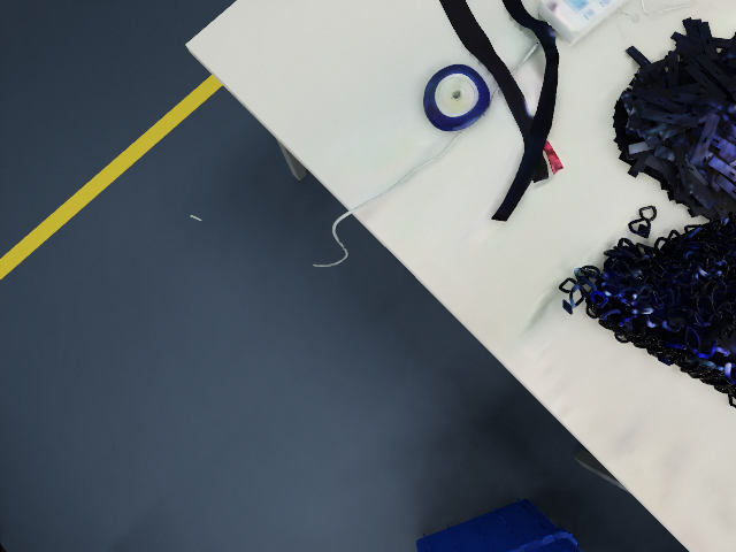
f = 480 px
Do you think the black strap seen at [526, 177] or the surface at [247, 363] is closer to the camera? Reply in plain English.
The closer one is the black strap seen at [526, 177].
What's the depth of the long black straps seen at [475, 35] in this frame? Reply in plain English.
Maybe 992 mm.
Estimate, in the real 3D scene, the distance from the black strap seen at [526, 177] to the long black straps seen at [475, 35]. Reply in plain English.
321 mm or so.
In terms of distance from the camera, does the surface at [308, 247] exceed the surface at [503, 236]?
Yes
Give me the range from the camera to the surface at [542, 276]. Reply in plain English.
It's 919 mm away.
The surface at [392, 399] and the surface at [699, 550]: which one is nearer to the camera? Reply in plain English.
The surface at [699, 550] is nearer the lens.
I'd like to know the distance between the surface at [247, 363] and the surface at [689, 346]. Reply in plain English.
Just about 1291 mm.
